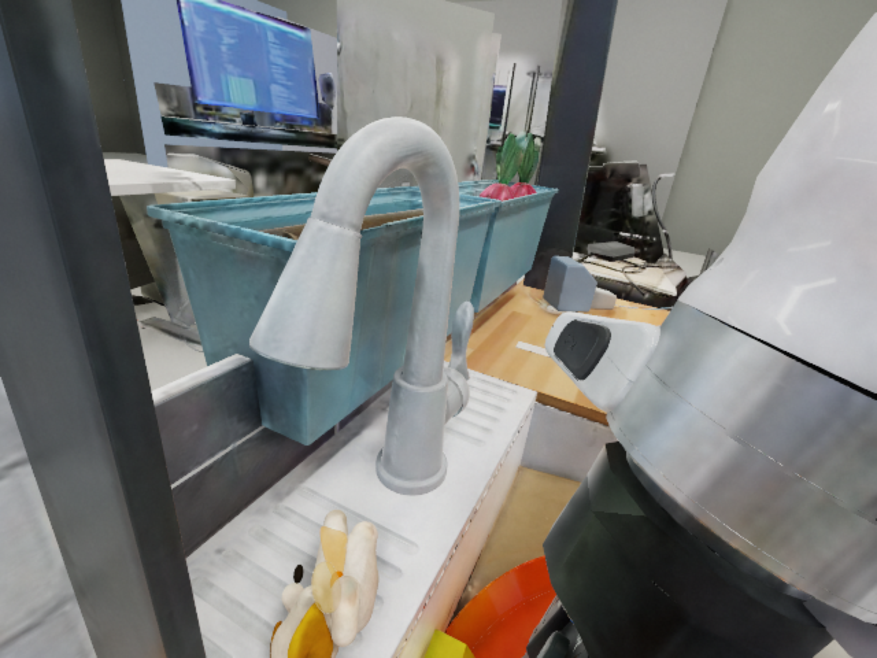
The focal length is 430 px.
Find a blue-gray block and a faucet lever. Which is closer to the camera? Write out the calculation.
Blue-gray block: at (569, 283), depth ≈ 62.2 cm
Faucet lever: at (459, 321), depth ≈ 30.1 cm
Comparison: 30.1 < 62.2
Answer: faucet lever
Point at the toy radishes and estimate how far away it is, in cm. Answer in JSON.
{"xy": [510, 155], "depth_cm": 50.9}
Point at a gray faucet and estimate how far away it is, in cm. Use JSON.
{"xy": [307, 295], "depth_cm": 15.4}
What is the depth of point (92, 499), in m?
0.111
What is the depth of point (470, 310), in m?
0.301
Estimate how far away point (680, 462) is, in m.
0.112
